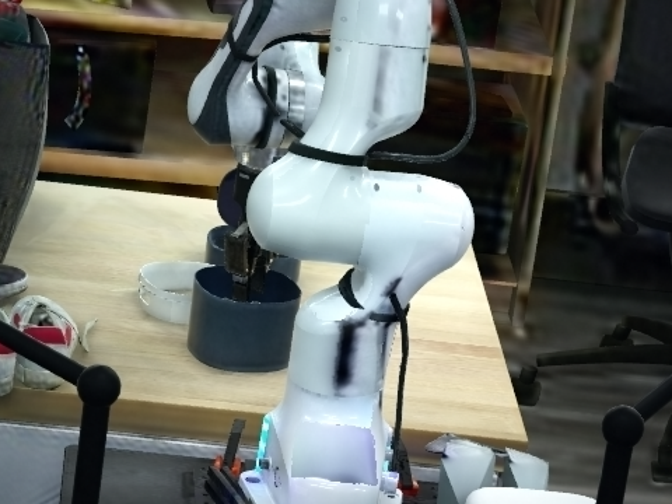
Now determine: pixel <81, 69> or pixel <339, 146>, which is farther from the camera?
Pixel <81, 69>

how far apart pixel <416, 262> and pixel <375, 487>
0.8 feet

Report the point-to-point distance between pixel <2, 483> and pixel <339, 146>.
2.4 feet

Based on this photo, what's the distance between pixel <230, 417> and pixel <81, 69>?
2.1 feet

i need the depth for pixel <2, 483>
13.0 feet

For this image, is pixel <416, 262> less than 6 feet away from the camera?
No

